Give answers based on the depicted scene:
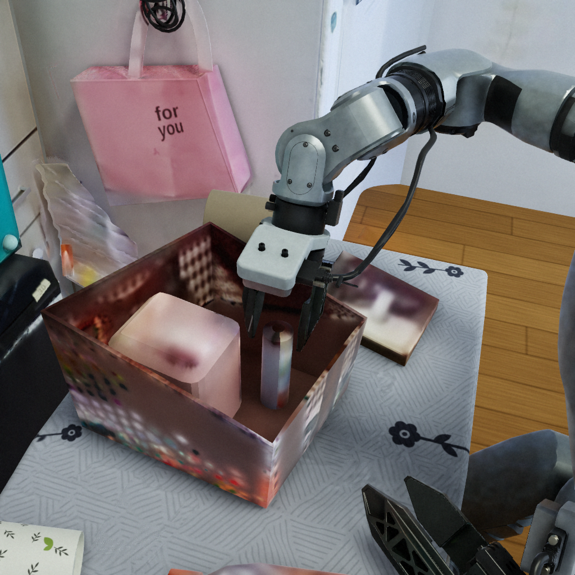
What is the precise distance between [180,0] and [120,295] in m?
0.802

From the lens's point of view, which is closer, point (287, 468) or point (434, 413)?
point (287, 468)

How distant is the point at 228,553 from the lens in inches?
21.39

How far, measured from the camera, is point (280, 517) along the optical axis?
571mm

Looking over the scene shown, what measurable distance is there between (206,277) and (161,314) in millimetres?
111

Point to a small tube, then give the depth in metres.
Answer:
(281, 351), 0.602 metres

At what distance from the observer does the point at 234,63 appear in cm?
126.6

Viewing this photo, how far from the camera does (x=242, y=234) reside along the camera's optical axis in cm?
82.3

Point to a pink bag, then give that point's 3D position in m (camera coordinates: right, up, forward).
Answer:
[172, 116], at (-0.232, 0.345, 1.274)

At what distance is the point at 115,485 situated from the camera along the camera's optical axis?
1.925 ft

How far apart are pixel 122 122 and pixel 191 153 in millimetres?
158

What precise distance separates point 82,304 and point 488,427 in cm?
130.1

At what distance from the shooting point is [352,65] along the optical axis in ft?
5.147

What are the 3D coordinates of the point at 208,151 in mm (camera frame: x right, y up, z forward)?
(-164, 281, 1300)

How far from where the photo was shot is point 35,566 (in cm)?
47.1

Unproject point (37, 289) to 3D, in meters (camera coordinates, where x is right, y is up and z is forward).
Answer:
(-0.421, -0.003, 1.064)

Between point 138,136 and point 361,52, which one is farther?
point 361,52

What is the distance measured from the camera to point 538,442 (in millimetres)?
743
